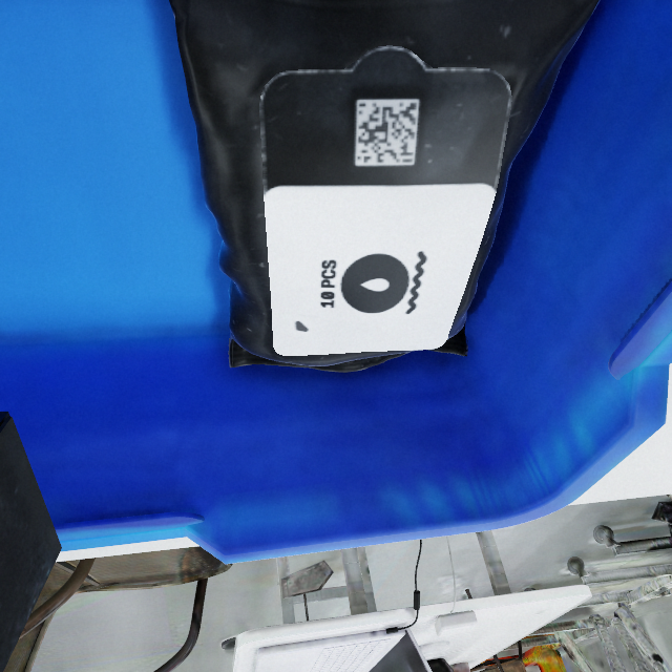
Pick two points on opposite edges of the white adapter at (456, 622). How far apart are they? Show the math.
Actual size ≈ 6.9 cm
Edges: (434, 627), (476, 619)
Size in the image = √((476 - 434)² + (627 - 619)²) = 43 px
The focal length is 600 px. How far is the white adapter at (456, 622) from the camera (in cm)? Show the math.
Depth = focal length × actual size / size in the image = 600 × 6.9 / 43 = 96.3 cm
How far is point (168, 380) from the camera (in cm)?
20.5
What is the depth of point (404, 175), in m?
0.135
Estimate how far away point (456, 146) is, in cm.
13.2
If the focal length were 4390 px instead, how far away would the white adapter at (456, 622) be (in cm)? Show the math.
Depth = focal length × actual size / size in the image = 4390 × 6.9 / 43 = 704.4 cm
